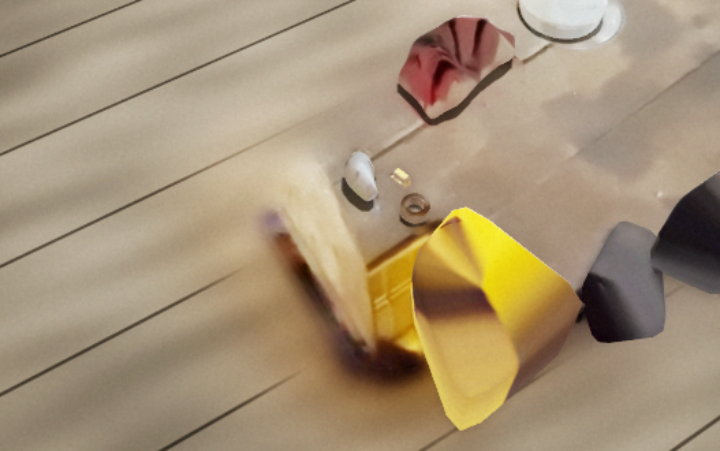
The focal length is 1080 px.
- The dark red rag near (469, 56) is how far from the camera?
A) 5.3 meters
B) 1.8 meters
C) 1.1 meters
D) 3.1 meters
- B) 1.8 meters
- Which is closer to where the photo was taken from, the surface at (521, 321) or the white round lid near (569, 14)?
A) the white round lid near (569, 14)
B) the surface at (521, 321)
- B) the surface at (521, 321)
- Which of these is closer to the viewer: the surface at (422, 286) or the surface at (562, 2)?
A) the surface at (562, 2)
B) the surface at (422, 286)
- B) the surface at (422, 286)
